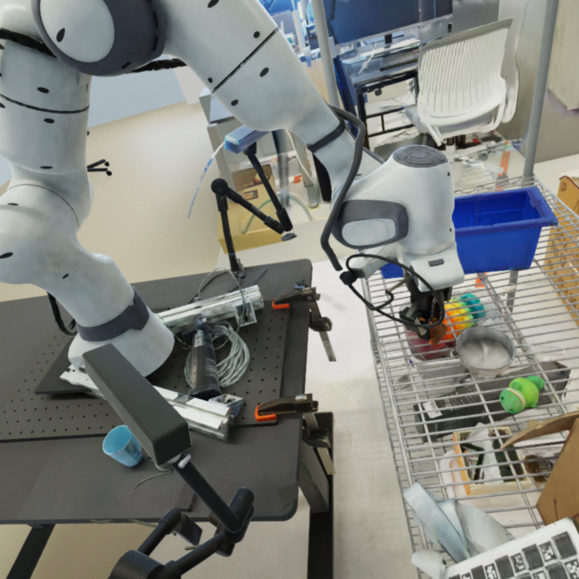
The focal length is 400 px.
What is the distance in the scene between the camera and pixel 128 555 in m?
0.485

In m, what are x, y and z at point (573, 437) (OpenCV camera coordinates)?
(0.303, 0.157, 0.423)

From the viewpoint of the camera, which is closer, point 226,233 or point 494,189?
point 226,233

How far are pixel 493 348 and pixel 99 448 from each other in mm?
746

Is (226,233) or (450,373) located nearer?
(226,233)

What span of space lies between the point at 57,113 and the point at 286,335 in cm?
54.2

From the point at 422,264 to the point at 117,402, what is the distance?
1.410ft

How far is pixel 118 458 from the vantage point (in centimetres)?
66.1

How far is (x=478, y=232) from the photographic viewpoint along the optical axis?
790mm

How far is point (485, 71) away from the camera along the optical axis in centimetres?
198.0

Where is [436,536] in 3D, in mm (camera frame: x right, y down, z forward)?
(190, 319, 520)

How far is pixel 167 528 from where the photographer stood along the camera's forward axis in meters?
0.552

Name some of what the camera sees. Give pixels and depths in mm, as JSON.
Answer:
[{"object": "silver pan", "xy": [484, 356], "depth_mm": 722}, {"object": "white chair", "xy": [450, 60], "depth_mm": 1892}, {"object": "green toy", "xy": [528, 393], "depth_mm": 626}, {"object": "pale gray strap", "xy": [456, 525], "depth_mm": 531}]

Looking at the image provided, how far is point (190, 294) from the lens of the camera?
1.018 m

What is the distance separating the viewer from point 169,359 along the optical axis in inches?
33.45

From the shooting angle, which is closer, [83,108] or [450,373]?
[83,108]

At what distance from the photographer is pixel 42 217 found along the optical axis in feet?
1.809

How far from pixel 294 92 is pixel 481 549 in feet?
2.030
